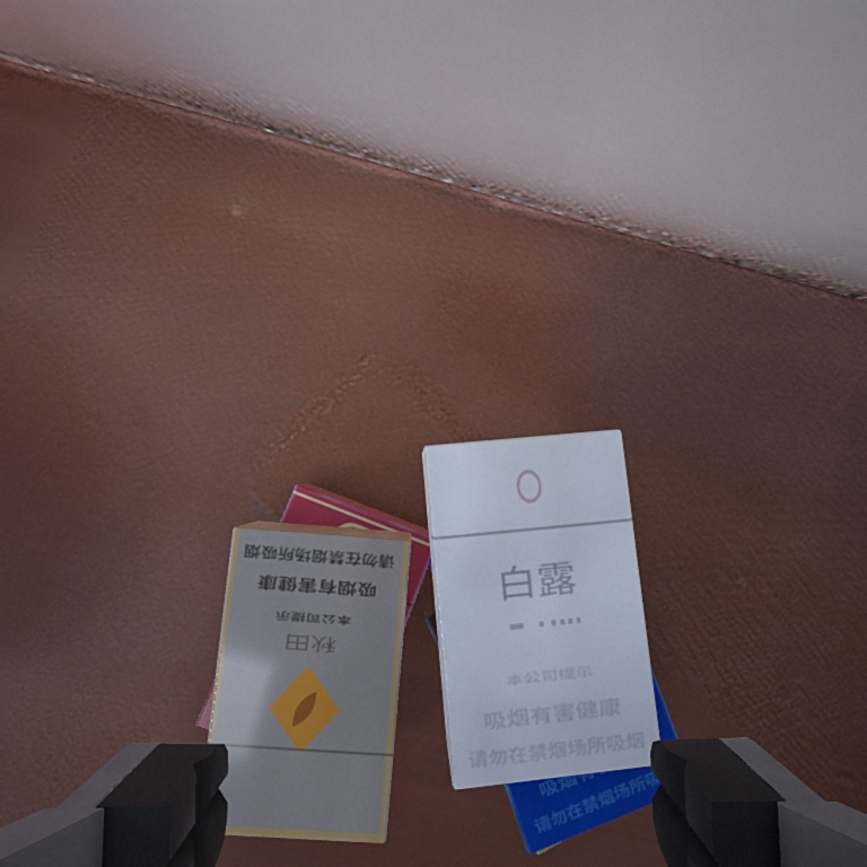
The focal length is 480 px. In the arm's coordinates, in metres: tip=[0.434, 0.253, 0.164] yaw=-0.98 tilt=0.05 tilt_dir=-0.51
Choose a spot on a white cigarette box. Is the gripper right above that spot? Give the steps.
White cigarette box: pixel (552, 549)
Going straight down, the gripper lands at: (423, 602)
Offset right in the picture ≈ 0.034 m
Offset up in the picture ≈ 0.030 m
Picture right, in the arm's axes = (cos(yaw), sin(yaw)) = (cos(-0.98), sin(-0.98)) = (0.557, -0.830)
Picture up, in the arm's axes = (-sin(yaw), cos(yaw)) = (0.830, 0.557)
Move = offset right × picture right + offset up × picture up = 0.034 × (0.557, -0.830) + 0.030 × (0.830, 0.557) = (0.044, -0.012) m
New position = tip + move = (0.434, 0.253) + (0.044, -0.012) = (0.478, 0.241) m
Length of the move = √(0.044² + (-0.012)²) = 0.046 m
Lined up (within 0.02 m)? 0.046 ≥ 0.02, so no
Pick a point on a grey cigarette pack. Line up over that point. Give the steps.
Grey cigarette pack: pixel (290, 612)
Going straight down, the gripper lands at: (423, 602)
Offset right in the picture ≈ -0.041 m
Offset up in the picture ≈ 0.009 m, after correcting for the viewing angle (in raw pixels, the point is below the landing spot)
Picture right, in the arm's axes = (cos(yaw), sin(yaw)) = (cos(-0.98), sin(-0.98)) = (0.557, -0.830)
Picture up, in the arm's axes = (-sin(yaw), cos(yaw)) = (0.830, 0.557)
Move = offset right × picture right + offset up × picture up = -0.041 × (0.557, -0.830) + 0.009 × (0.830, 0.557) = (-0.015, 0.039) m
New position = tip + move = (0.434, 0.253) + (-0.015, 0.039) = (0.419, 0.292) m
Length of the move = √((-0.015)² + 0.039²) = 0.042 m
Lined up to begin with (within 0.02 m)? 0.042 ≥ 0.02, so no
